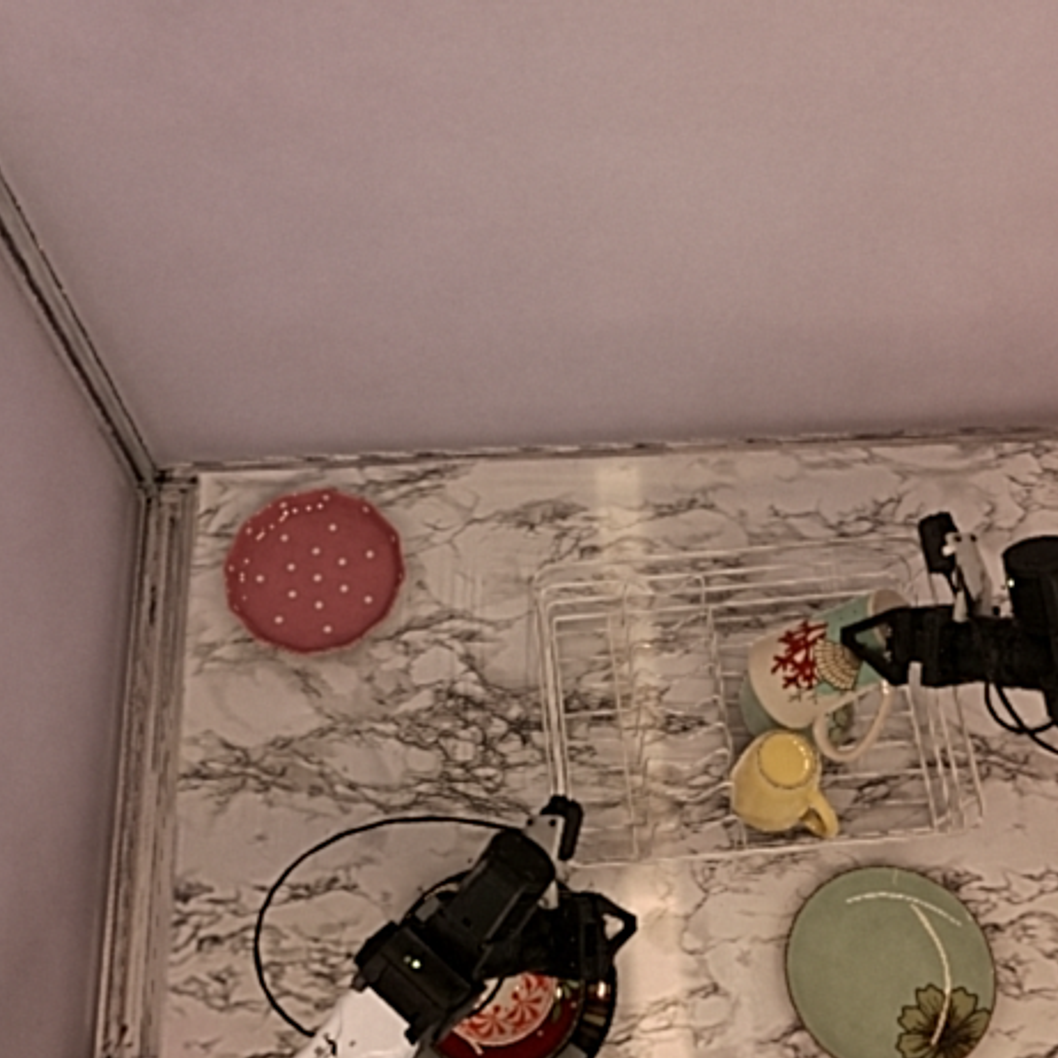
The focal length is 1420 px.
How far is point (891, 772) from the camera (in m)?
1.433
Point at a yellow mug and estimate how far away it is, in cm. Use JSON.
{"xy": [792, 781], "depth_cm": 132.2}
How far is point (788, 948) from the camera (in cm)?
135.9
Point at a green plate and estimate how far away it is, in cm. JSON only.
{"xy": [873, 958], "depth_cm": 137.5}
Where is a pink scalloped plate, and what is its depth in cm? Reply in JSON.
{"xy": [308, 542], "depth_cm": 156.8}
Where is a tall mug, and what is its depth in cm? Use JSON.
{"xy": [792, 694], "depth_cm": 128.7}
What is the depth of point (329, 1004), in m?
1.366
